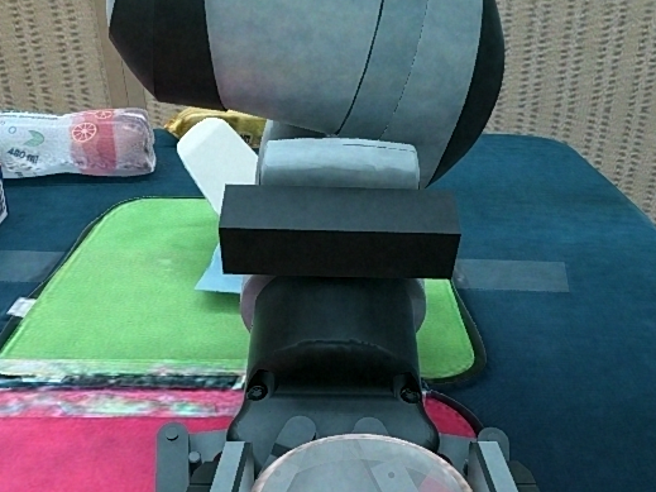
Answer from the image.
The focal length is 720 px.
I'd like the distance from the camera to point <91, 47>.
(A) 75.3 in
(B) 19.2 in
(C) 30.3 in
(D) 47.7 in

(D) 47.7 in

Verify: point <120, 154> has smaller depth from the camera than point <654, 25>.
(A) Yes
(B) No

(A) Yes

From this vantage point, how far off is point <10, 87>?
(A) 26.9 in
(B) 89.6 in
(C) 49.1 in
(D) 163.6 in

(C) 49.1 in

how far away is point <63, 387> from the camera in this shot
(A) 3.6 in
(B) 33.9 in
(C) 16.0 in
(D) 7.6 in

(C) 16.0 in

